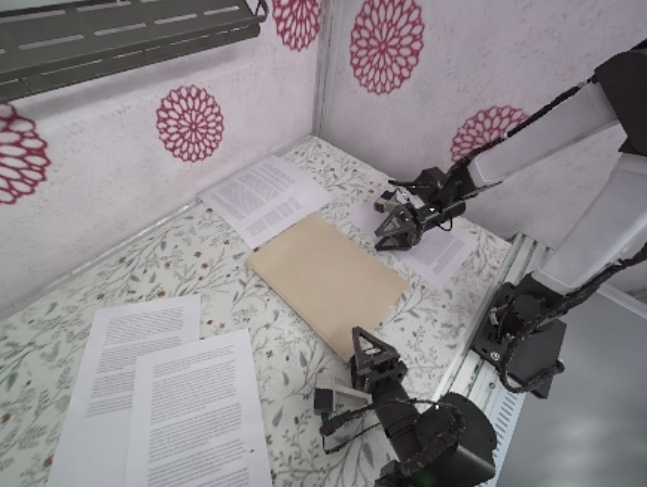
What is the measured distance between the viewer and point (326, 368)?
0.419 meters

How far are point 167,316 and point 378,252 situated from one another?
50.6cm

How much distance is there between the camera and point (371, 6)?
2.018 ft

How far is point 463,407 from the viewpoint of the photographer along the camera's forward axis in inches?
10.36

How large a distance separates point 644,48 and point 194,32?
21.48 inches

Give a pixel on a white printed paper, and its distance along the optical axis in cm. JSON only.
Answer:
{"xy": [266, 177], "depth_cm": 70.9}

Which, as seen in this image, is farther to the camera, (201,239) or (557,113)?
(201,239)

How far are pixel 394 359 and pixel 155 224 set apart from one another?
2.146ft

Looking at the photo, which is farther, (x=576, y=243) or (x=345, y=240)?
(x=345, y=240)

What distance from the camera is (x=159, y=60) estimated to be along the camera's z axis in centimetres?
35.1

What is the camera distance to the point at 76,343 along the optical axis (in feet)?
1.233

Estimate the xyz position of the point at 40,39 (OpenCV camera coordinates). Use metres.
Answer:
(-0.370, -0.262, 0.275)

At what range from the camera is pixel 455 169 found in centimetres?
47.4

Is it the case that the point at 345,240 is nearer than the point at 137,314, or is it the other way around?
the point at 137,314

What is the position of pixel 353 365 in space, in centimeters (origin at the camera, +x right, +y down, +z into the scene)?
(4.9, 23.0, 41.2)

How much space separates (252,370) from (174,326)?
18.3 centimetres

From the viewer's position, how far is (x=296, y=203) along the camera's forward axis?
662 millimetres

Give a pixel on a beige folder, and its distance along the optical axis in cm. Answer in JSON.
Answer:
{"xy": [304, 267], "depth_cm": 52.8}

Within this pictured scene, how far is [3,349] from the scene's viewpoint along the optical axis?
1.152 ft
